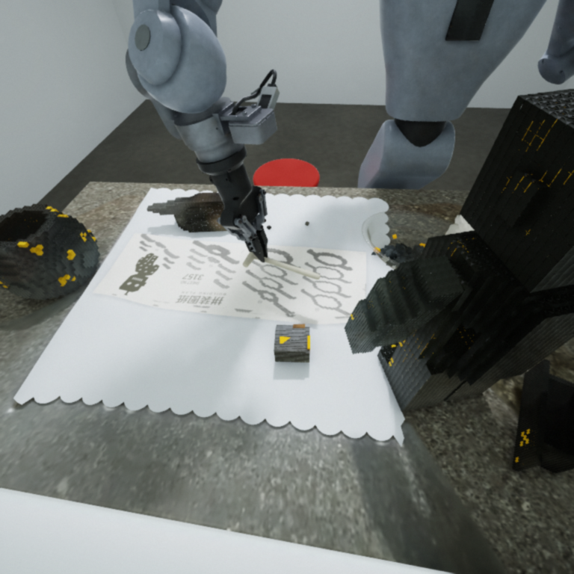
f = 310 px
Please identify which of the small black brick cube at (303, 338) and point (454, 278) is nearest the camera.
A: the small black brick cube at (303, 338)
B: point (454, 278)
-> B
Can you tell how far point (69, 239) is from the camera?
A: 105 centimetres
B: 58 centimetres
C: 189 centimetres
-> B
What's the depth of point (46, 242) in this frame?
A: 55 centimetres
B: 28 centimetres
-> A
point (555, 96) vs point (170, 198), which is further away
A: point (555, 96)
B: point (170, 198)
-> B
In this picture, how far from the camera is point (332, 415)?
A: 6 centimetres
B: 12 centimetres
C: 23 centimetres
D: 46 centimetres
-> D
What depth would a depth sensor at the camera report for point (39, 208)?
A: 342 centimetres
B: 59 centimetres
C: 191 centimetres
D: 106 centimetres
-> B
